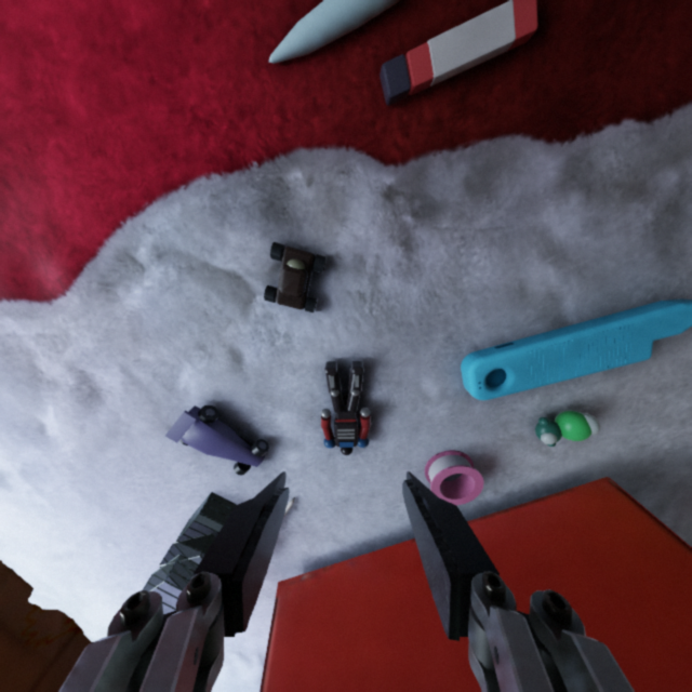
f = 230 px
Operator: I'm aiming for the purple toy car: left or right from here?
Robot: Left for the purple toy car.
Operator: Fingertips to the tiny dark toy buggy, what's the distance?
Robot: Close to 10.8 cm.
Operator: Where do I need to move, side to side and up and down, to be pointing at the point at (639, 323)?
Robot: 18.4 cm to the right and 8.3 cm up.
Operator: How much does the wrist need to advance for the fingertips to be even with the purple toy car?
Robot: Approximately 4.5 cm.
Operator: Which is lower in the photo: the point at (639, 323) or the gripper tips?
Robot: The gripper tips are lower in the photo.
